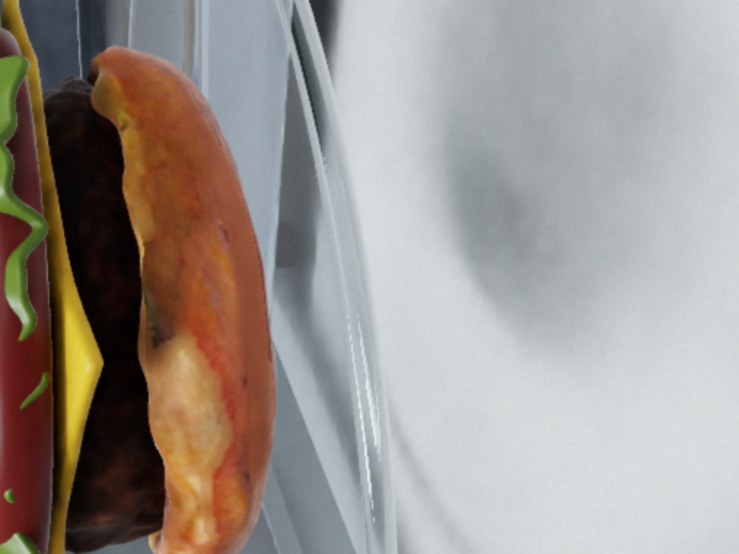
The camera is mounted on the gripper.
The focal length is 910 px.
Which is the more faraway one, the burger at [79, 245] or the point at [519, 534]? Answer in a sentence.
From the camera's viewpoint, the farther of the burger at [79, 245] and the point at [519, 534] is the point at [519, 534].
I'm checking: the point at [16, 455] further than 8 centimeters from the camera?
Yes.
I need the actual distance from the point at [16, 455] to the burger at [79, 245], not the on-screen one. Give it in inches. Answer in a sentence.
The straight-line distance between the point at [16, 455] and the burger at [79, 245] is 1.4 inches.
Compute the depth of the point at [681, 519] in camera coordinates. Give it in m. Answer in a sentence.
The point at [681, 519] sits 0.199 meters from the camera.
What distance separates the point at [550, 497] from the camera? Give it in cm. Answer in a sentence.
Seen from the camera, the point at [550, 497] lies at a depth of 25.0 centimeters.
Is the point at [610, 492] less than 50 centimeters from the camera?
Yes.
